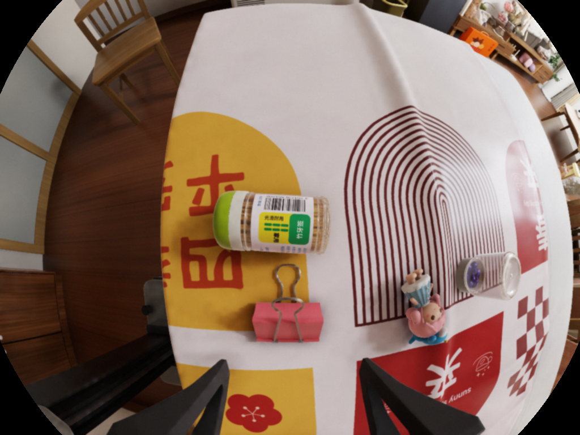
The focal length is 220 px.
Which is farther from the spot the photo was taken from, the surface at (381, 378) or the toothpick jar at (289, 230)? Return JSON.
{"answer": "toothpick jar at (289, 230)"}
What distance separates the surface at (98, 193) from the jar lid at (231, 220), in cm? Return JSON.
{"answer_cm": 142.0}
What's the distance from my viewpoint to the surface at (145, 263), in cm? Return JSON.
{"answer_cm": 89.6}
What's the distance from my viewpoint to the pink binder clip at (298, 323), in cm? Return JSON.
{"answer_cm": 13.9}
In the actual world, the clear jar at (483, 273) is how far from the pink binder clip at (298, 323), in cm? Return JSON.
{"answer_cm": 15.8}
